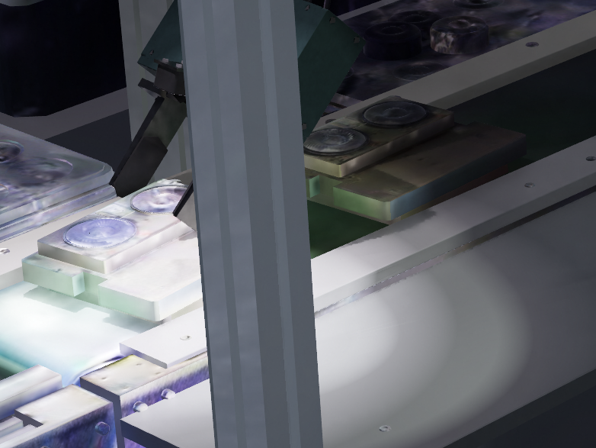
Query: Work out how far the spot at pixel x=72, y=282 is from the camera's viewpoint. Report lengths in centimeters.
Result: about 172 cm
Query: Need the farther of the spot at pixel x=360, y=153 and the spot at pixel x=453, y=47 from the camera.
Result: the spot at pixel x=453, y=47
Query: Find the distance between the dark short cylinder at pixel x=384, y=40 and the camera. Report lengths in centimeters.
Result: about 215 cm
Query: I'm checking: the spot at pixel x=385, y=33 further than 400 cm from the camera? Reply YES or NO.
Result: NO
